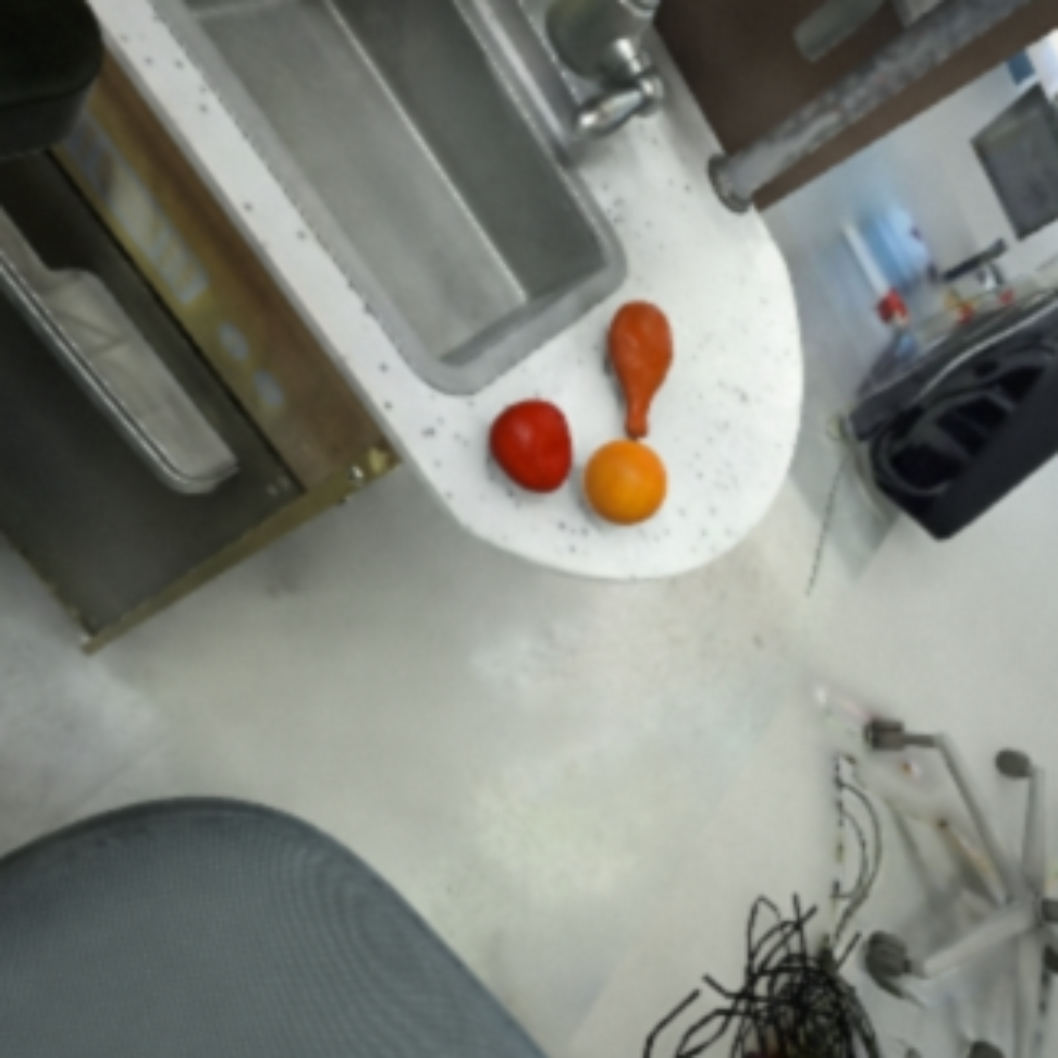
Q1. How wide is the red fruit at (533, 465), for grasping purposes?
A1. 3.8cm

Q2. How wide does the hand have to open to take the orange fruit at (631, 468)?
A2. 4.0cm

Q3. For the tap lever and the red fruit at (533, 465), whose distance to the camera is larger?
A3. the tap lever

